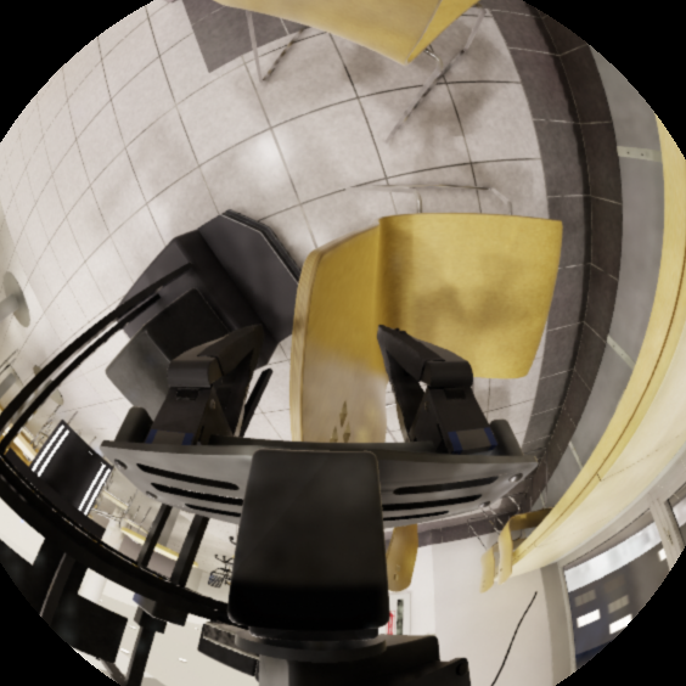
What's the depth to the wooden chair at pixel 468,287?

About 20.1in

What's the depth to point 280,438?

About 61.0in

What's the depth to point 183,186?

About 31.4in

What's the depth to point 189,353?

About 3.8in

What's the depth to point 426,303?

About 21.7in

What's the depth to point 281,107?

About 25.6in

